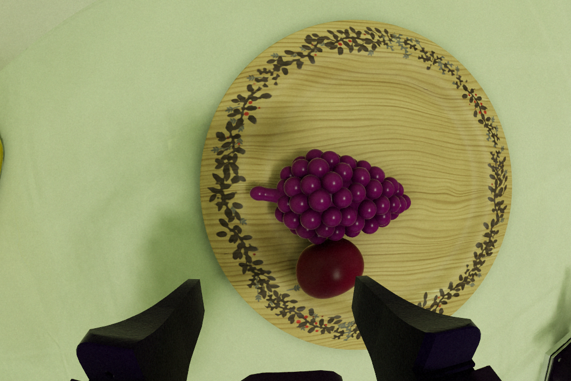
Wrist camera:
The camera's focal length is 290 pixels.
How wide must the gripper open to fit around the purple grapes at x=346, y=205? roughly 7.8 cm
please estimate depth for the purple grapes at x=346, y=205 roughly 18.2 cm
